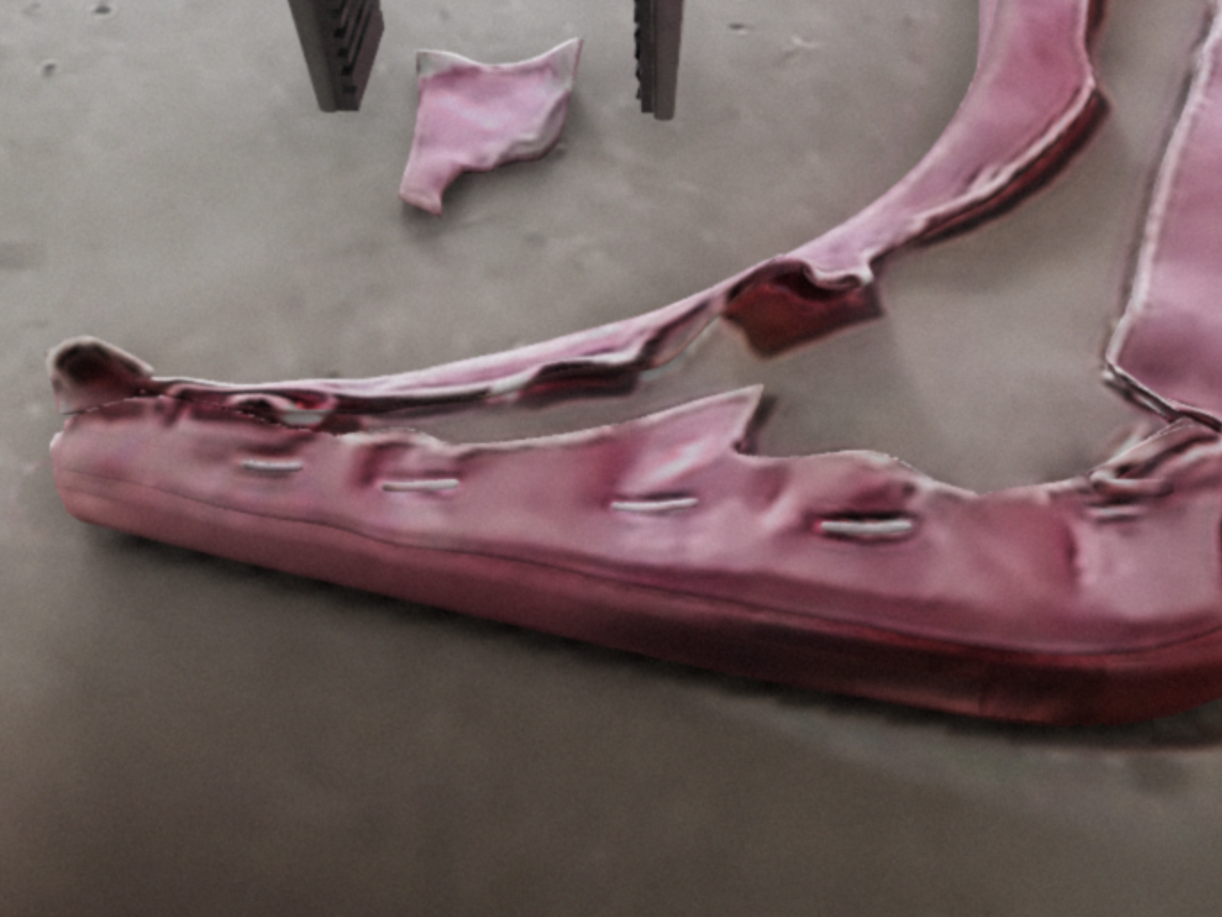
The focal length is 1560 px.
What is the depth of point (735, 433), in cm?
20.5
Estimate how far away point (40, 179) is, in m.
0.291
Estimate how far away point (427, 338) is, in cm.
25.2
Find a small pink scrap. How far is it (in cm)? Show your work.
Location: (522, 109)
Edge pixels: (416, 117), (562, 134)
Apparent size = √((562 - 416)² + (134 - 117)²) = 147 px
Actual size ≈ 2.7 cm
Depth = focal length · actual size / apparent size = 1560 · 2.7 / 147 = 28.7 cm
